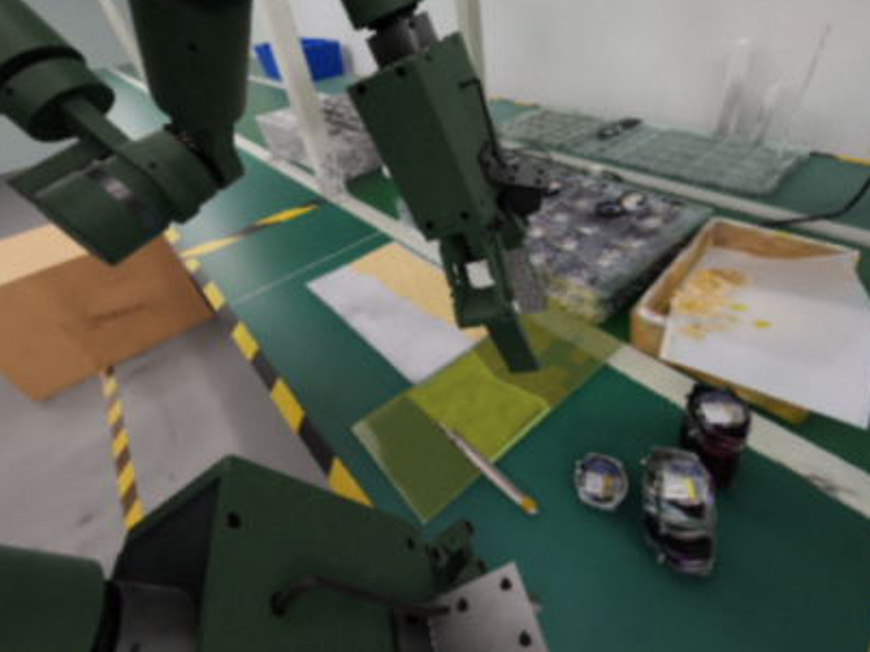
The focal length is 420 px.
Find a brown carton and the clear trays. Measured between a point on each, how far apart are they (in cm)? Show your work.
Brown carton: pixel (27, 332), depth ≈ 144.7 cm
Clear trays: pixel (706, 154), depth ≈ 90.7 cm
Difference across the image ≈ 210.9 cm
Depth difference = 144.7 − 90.7 = 54.0 cm
Straight-line distance = √(difference across the image² + depth difference²) = √(210.9² + 54.0²) = 217.7 cm
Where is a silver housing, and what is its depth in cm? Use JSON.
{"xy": [591, 477], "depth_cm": 37.3}
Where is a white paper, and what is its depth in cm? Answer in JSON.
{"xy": [806, 364], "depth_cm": 39.2}
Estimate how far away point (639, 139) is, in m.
1.025
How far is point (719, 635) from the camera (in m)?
0.289
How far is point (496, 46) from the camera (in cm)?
140.3
